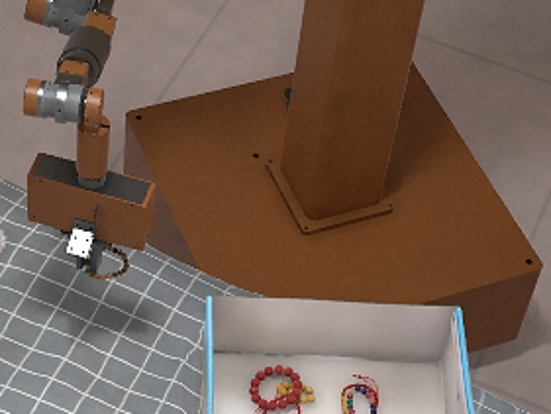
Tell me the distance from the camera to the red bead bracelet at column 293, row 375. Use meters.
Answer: The red bead bracelet at column 293, row 375 sits about 2.19m away.
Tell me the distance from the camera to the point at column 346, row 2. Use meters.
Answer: The point at column 346, row 2 sits about 2.36m away.
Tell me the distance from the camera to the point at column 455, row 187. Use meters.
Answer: The point at column 455, row 187 sits about 2.83m away.
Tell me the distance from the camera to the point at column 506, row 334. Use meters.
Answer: The point at column 506, row 334 sits about 2.86m away.
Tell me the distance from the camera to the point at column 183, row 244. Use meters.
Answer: The point at column 183, row 244 sits about 2.71m away.
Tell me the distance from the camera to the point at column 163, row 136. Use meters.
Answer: The point at column 163, row 136 sits about 2.84m away.
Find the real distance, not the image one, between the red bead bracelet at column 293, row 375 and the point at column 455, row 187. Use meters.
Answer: About 0.75m, straight-line.
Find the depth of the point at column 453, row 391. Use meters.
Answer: It's about 2.16m away.
